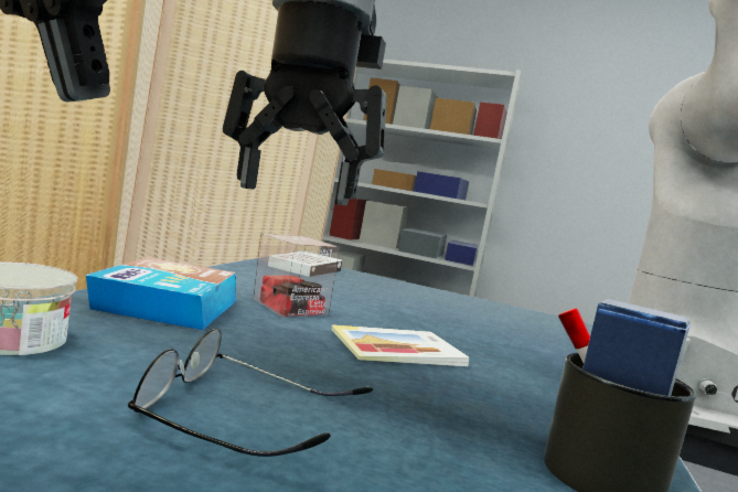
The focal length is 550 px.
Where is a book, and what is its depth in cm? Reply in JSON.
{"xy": [435, 350], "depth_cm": 67.2}
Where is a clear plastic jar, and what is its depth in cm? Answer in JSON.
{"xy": [11, 323], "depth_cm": 46.8}
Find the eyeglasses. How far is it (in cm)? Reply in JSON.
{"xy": [202, 363], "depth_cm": 49.3}
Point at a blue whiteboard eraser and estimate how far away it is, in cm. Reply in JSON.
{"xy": [633, 360], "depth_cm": 39.3}
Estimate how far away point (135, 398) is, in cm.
39.1
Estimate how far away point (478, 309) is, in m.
1.034
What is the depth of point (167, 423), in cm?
37.2
